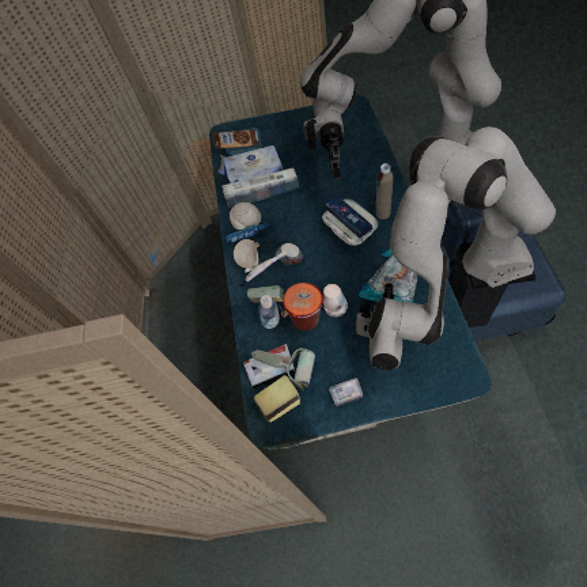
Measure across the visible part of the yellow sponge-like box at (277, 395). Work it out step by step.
Physical span ≈ 10.8 cm
Edges: (260, 408), (293, 385)
Apparent span = √((293 - 260)² + (408 - 385)²) = 40 px
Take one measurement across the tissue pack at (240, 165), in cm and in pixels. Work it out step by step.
Physical span ≈ 22.9 cm
Edges: (218, 170), (279, 159)
Apparent span = √((279 - 218)² + (170 - 159)²) = 62 px
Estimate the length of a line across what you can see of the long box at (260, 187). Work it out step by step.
Physical span ≈ 27.3 cm
Edges: (225, 196), (297, 178)
Apparent span = √((297 - 225)² + (196 - 178)²) = 74 px
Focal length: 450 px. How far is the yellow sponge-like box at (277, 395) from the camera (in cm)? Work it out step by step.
Depth = focal length × physical span / apparent span = 450 × 10.8 / 40 = 121.5 cm
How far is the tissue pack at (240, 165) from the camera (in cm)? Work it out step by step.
Depth = focal length × physical span / apparent span = 450 × 22.9 / 62 = 166.2 cm
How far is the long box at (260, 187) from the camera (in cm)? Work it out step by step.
Depth = focal length × physical span / apparent span = 450 × 27.3 / 74 = 166.0 cm
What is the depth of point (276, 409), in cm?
123.5
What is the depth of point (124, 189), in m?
2.002
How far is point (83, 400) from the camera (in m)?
0.463
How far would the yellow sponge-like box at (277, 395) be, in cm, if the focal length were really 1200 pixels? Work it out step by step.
Depth = focal length × physical span / apparent span = 1200 × 10.8 / 40 = 324.0 cm
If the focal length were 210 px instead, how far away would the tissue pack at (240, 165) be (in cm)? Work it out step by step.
Depth = focal length × physical span / apparent span = 210 × 22.9 / 62 = 77.6 cm
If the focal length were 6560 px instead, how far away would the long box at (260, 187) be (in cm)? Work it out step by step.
Depth = focal length × physical span / apparent span = 6560 × 27.3 / 74 = 2420.1 cm
